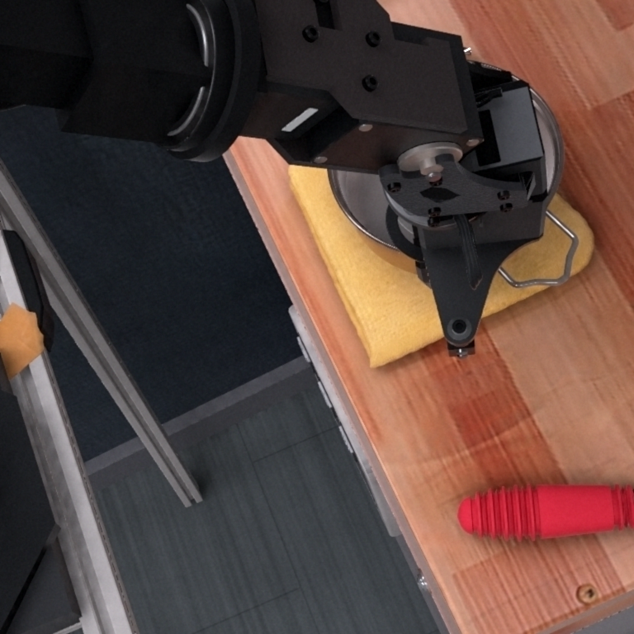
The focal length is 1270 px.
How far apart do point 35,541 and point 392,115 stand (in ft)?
0.94

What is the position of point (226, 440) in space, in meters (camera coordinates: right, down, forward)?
(-0.098, 0.134, 1.380)

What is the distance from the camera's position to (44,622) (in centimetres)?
53.9

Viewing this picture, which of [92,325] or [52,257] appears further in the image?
[92,325]

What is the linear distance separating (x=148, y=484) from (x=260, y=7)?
108.5 cm

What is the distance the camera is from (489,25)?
652 mm

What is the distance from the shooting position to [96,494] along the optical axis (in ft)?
4.52

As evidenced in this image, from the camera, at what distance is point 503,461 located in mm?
569

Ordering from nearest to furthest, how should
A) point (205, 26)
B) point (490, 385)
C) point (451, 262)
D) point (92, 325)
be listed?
point (205, 26)
point (451, 262)
point (490, 385)
point (92, 325)

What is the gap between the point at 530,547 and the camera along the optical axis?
0.55 metres

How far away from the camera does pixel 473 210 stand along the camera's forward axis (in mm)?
419

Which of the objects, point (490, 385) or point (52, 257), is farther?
point (52, 257)

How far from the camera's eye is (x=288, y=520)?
1.34 meters

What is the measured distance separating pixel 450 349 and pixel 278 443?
895 millimetres

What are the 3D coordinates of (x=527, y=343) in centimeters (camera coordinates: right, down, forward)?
(9.7, 1.2, 58.7)

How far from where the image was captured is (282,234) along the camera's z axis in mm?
624

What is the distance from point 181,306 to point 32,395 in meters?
0.52

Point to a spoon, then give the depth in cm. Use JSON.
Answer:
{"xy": [520, 516], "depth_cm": 54.0}
